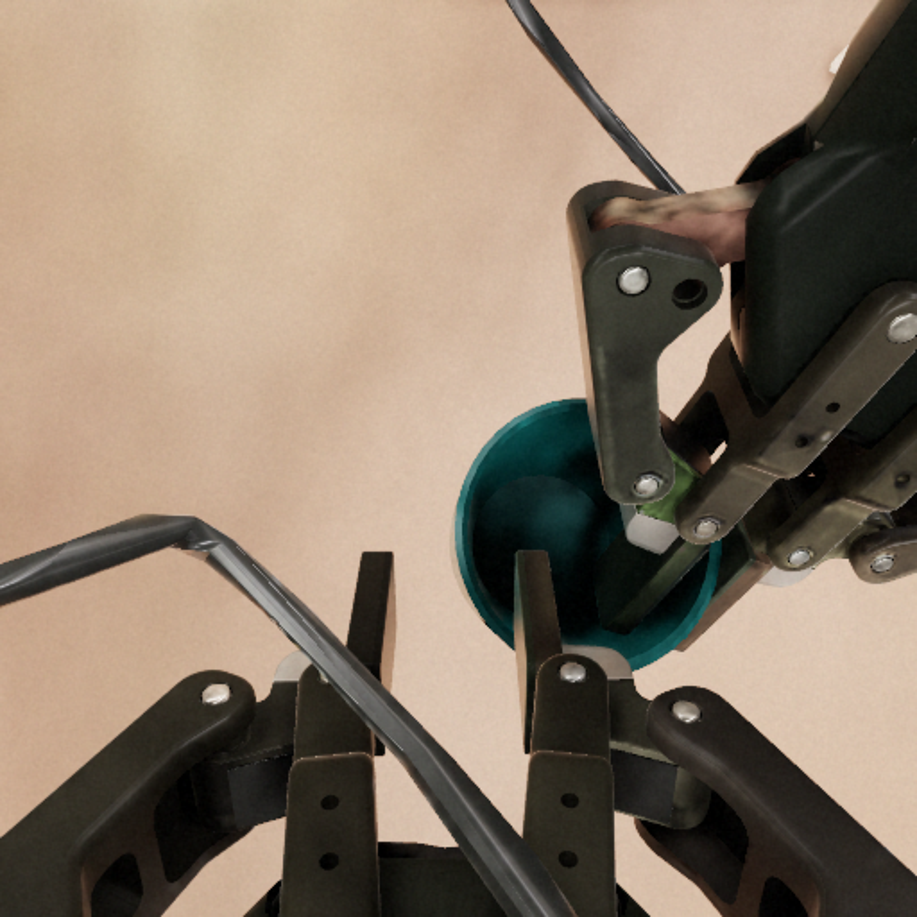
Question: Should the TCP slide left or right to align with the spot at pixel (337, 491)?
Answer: left

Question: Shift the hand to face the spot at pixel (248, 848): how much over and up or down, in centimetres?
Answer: left: 10.5 centimetres and down: 26.1 centimetres

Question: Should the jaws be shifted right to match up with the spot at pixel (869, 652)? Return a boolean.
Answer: true

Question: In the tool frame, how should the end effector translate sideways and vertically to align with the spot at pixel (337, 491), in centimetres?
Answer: left: 6.6 centimetres and down: 11.9 centimetres

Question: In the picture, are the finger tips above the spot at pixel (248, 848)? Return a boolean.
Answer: true

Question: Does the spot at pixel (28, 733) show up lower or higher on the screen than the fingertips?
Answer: lower

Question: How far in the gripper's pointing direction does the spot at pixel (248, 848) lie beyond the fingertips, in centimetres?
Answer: 14.0 centimetres

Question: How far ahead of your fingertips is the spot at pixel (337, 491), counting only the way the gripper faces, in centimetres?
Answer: 25.7 centimetres

